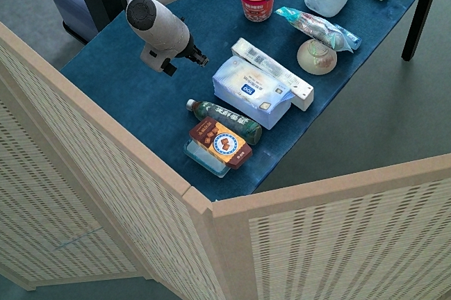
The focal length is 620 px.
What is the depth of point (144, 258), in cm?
206.9
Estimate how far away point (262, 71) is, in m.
1.701
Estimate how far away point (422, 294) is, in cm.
144.5
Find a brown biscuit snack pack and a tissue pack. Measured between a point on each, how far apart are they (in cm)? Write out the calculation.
Brown biscuit snack pack: at (226, 140), depth ≈ 161.7 cm
Tissue pack: at (244, 83), depth ≈ 168.7 cm
Gap across the image ≈ 16.3 cm
Depth gap = 168.7 - 161.7 = 7.0 cm
Total distance = sqrt(gap across the image^2 + depth gap^2) = sqrt(16.3^2 + 7.0^2) = 17.7 cm
